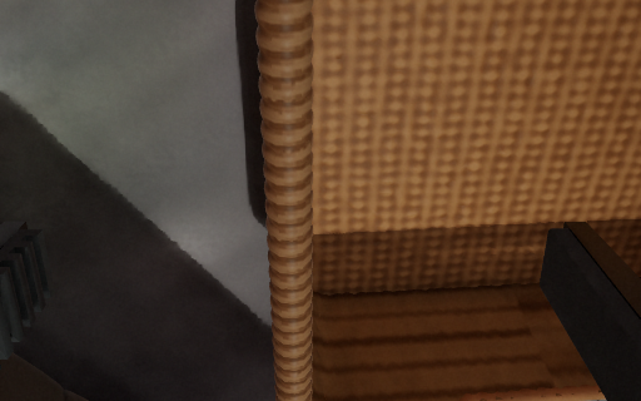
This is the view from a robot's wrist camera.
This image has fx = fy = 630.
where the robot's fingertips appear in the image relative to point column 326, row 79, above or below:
below
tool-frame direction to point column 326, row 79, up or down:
down
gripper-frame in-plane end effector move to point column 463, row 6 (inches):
2.4 right, 0.8 up
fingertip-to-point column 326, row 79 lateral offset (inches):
0.3 right
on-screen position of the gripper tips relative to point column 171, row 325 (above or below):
above
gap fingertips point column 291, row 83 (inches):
1.8
